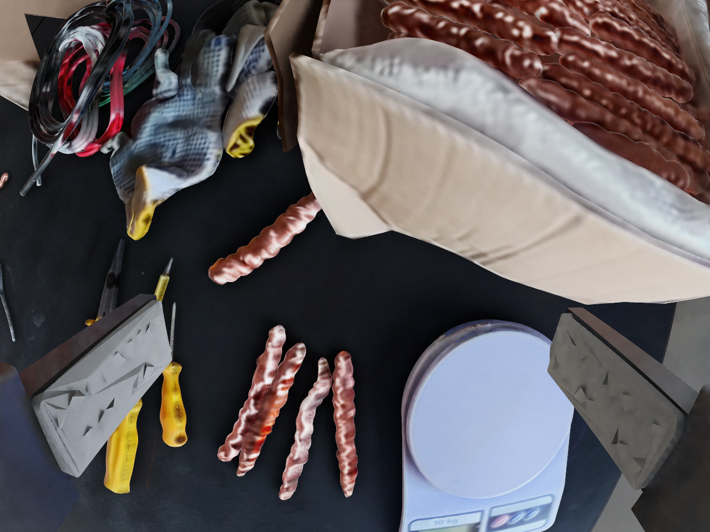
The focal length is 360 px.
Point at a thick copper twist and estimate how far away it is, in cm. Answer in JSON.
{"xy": [243, 257], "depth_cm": 27.0}
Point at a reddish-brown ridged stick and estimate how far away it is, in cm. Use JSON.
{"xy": [667, 83], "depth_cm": 14.2}
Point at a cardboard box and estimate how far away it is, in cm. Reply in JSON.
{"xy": [557, 205], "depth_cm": 11.3}
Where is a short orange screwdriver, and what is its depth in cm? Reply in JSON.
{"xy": [169, 416], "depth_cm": 25.8}
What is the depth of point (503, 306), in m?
0.285
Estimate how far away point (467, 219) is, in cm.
17.2
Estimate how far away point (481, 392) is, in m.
0.239
